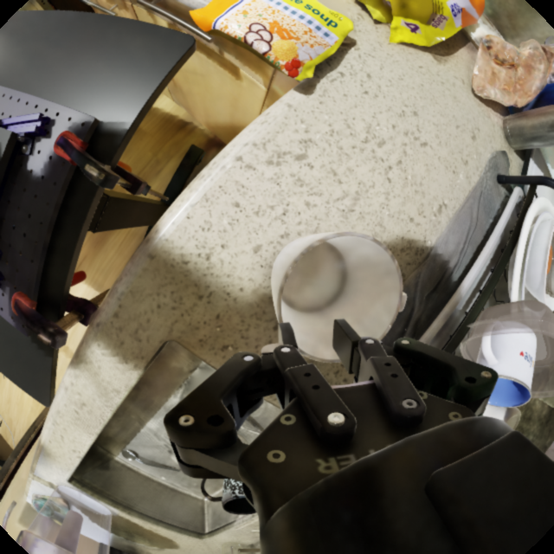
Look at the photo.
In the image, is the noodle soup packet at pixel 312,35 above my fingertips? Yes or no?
Yes.
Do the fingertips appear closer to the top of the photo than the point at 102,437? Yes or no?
Yes.
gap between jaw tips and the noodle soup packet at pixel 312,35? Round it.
Something like 31 centimeters.
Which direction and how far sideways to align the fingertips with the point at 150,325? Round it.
Roughly 16 centimeters left.
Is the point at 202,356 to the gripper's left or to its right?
Looks like left.
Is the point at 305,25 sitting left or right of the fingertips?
From what I can see, right.
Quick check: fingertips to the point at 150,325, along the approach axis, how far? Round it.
10 centimeters ahead.
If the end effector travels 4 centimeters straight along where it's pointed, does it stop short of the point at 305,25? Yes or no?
yes
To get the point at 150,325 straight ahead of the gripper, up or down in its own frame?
Move down.
